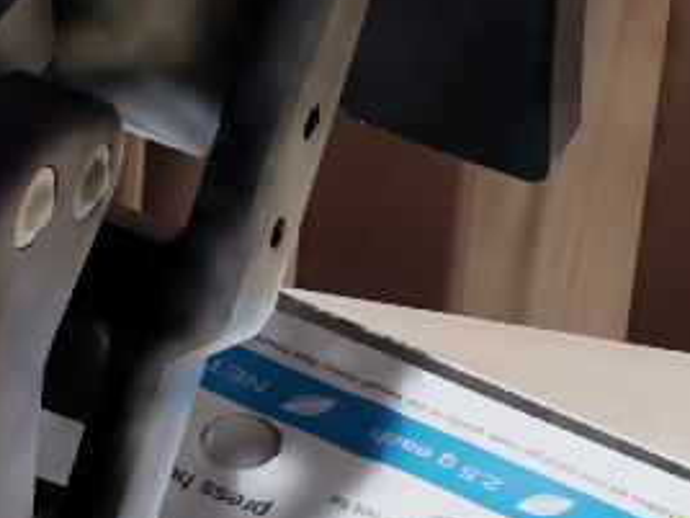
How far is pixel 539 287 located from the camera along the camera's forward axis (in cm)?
175.6

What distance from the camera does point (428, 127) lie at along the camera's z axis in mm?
557

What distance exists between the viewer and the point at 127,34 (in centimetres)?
43.7

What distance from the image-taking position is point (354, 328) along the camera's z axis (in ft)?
1.852

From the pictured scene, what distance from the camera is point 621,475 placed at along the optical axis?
55.1 cm

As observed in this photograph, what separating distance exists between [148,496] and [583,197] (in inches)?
51.96

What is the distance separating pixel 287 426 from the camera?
55.1cm

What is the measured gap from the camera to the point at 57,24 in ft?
1.430

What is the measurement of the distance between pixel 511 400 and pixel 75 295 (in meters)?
0.108

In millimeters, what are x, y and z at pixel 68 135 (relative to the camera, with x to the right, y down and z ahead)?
(-19, -9, 419)

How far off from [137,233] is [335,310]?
0.233 meters

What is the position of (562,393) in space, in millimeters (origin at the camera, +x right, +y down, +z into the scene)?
(24, 15, 679)

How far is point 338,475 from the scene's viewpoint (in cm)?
54.7

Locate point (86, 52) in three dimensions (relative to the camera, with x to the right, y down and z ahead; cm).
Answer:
(-1.9, -1.5, 43.8)

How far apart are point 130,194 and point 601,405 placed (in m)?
0.144

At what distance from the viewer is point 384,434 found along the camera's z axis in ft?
1.810
